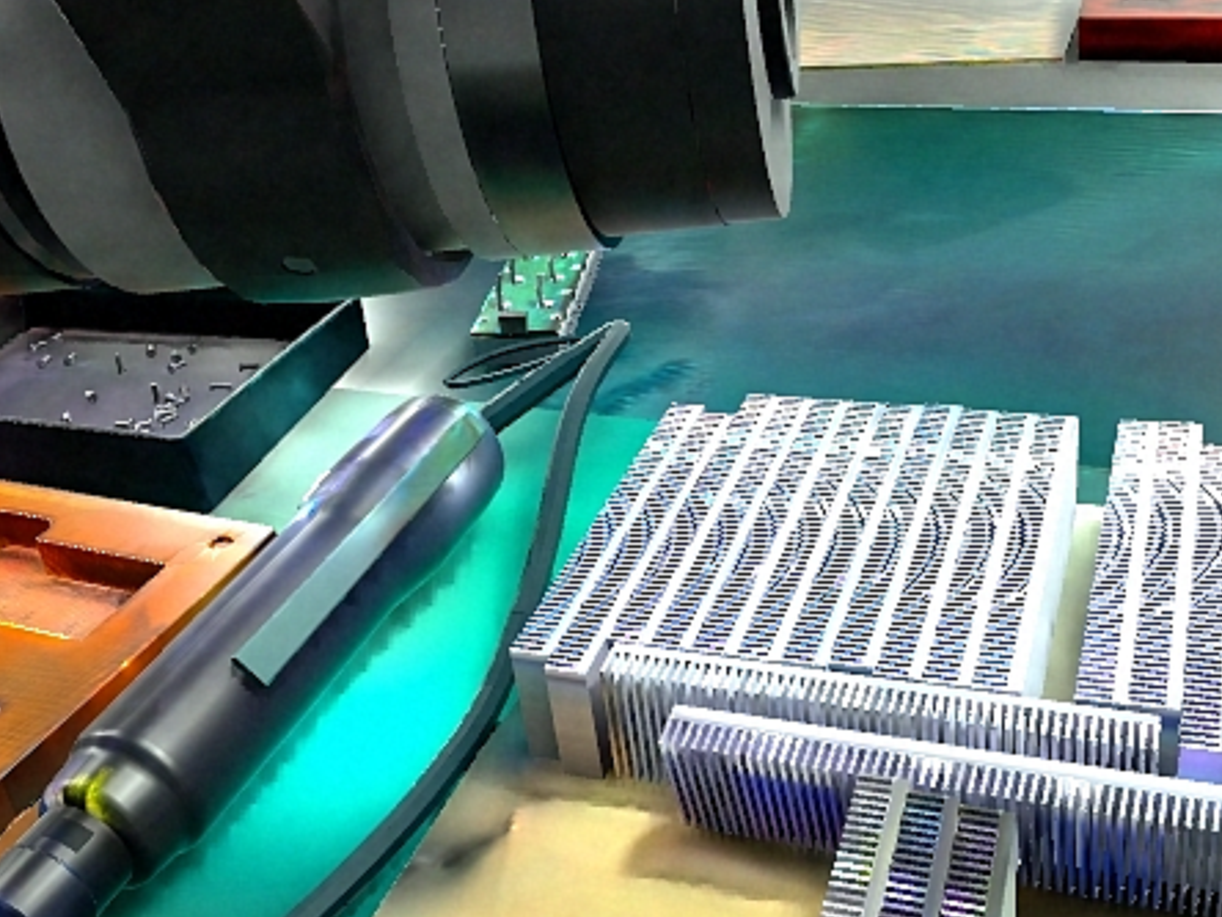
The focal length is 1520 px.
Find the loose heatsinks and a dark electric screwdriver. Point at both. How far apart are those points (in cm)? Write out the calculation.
Loose heatsinks: pixel (725, 750), depth ≈ 43.3 cm
Dark electric screwdriver: pixel (199, 703), depth ≈ 47.6 cm
Gap in the image plane ≈ 16.3 cm
Depth gap = 47.6 - 43.3 = 4.3 cm
Total distance = √(gap in the image plane² + depth gap²) = √(16.3² + 4.3²) = 16.9 cm
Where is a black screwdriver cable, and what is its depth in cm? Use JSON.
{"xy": [543, 384], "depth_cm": 66.9}
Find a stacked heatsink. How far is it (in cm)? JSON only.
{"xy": [595, 615], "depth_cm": 49.6}
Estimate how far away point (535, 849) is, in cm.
46.6
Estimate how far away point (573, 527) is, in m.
0.629
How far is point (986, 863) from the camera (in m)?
0.384
